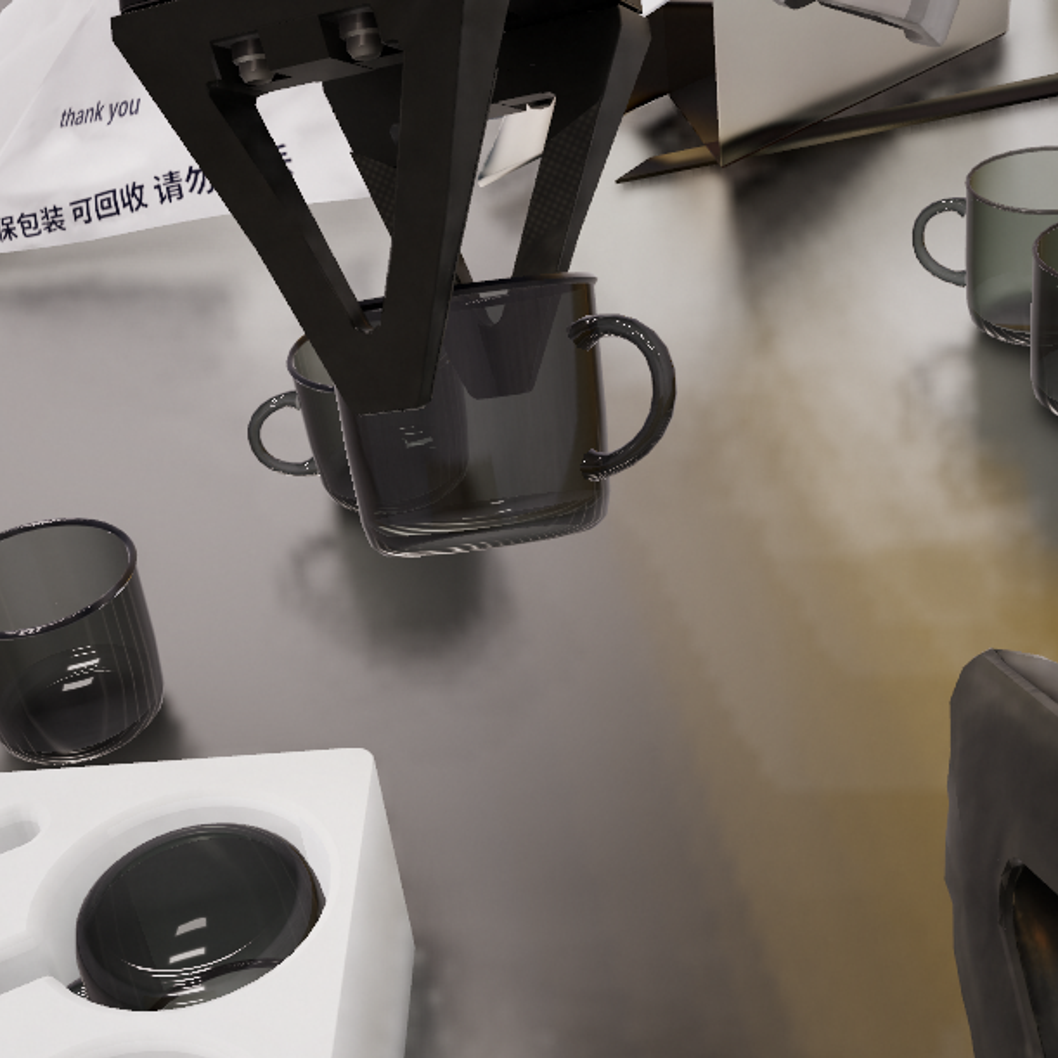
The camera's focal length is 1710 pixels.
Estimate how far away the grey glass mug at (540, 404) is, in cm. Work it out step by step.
Real span ≈ 6.4 cm
Opposite edges: (343, 438), (676, 382)
Apparent span = √((676 − 343)² + (438 − 382)²) = 338 px
Distance = focal length × real span / apparent span = 1710 × 6.4 / 338 = 32.4 cm
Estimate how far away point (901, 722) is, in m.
0.433
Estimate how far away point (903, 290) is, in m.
0.620
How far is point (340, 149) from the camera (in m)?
0.720
